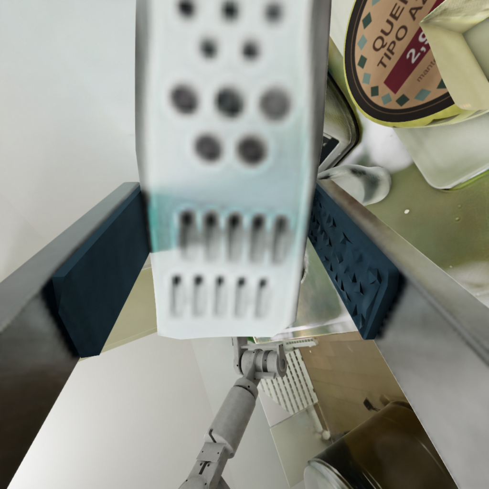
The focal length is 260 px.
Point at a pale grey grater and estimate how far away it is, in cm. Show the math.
Pixel: (227, 115)
Opposite edges: (138, 169), (318, 169)
Size in the image = 318 - 138 = 180 px
Real size ≈ 5.3 cm
Distance = focal length · real size / size in the image = 260 · 5.3 / 180 = 7.7 cm
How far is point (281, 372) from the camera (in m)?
0.69
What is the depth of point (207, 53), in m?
0.07
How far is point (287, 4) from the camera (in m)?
0.07
